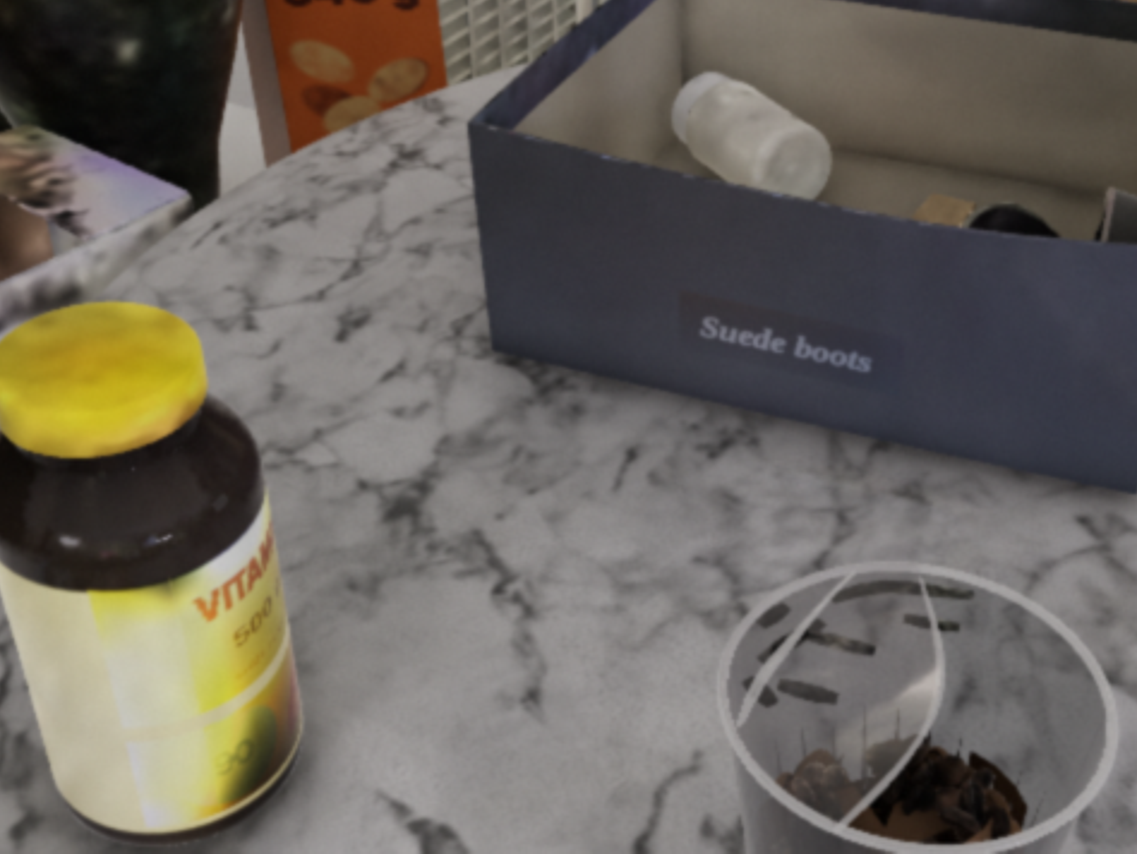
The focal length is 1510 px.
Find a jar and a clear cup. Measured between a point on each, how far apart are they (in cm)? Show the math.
Jar: pixel (135, 605), depth ≈ 41.1 cm
Clear cup: pixel (963, 648), depth ≈ 41.0 cm
Difference in the image plane ≈ 22.6 cm
Depth difference = 41.1 - 41.0 = 0.1 cm
Straight-line distance = √(difference in the image plane² + depth difference²) = √(22.6² + 0.1²) = 22.6 cm
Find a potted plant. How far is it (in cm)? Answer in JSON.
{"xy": [87, 34], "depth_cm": 87.7}
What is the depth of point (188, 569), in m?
0.414
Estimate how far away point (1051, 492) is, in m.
0.629
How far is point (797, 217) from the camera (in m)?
0.602
